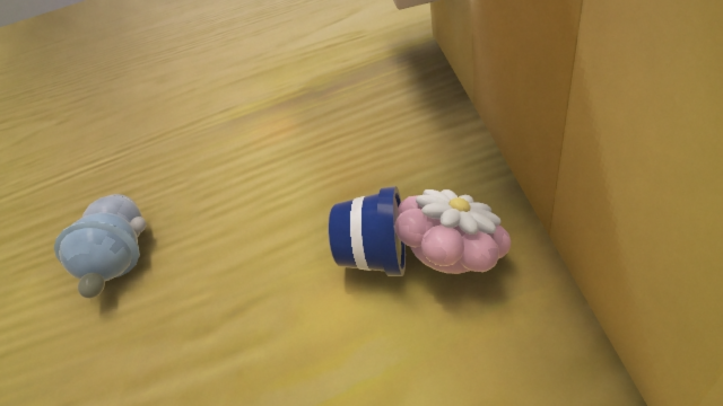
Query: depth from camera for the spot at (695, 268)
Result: 7.0 cm
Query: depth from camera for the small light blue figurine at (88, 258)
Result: 13.1 cm
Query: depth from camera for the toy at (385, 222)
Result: 11.2 cm
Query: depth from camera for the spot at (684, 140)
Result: 6.6 cm
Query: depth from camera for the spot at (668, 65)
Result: 6.6 cm
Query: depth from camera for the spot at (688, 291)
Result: 7.2 cm
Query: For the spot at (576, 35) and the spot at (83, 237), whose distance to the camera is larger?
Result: the spot at (83, 237)
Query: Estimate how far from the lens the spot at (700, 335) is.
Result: 7.2 cm
